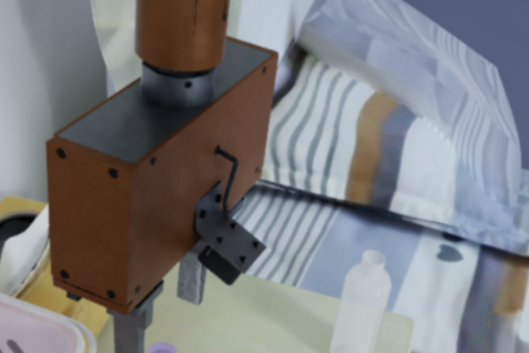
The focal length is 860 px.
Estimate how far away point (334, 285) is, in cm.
102.5
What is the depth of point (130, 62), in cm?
71.7
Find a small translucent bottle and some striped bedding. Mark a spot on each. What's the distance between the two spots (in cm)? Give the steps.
Small translucent bottle: at (362, 331), depth: about 72.3 cm
Striped bedding: at (346, 74), depth: about 133.3 cm
Gap across the image: about 35.9 cm
Depth gap = 133.3 - 72.3 = 61.0 cm
Straight-line distance = sqrt(gap across the image^2 + depth gap^2) = sqrt(35.9^2 + 61.0^2) = 70.8 cm
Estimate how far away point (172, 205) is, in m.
0.420
